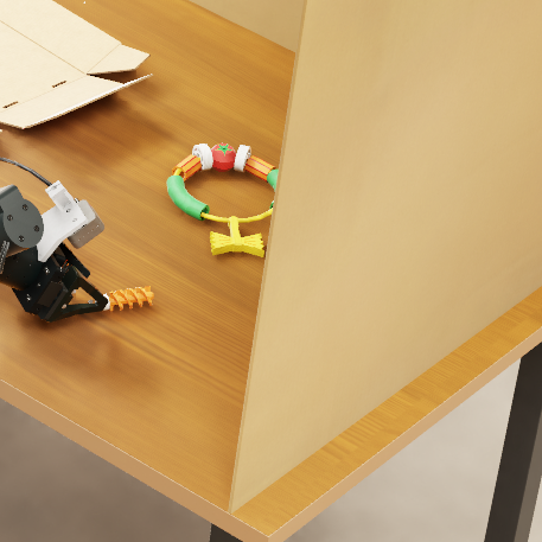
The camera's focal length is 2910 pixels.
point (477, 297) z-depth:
3.34 metres
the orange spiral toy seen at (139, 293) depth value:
3.34 metres
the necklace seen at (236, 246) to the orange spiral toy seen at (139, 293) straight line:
0.17 metres
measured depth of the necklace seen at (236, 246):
3.45 metres
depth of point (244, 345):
3.31 metres
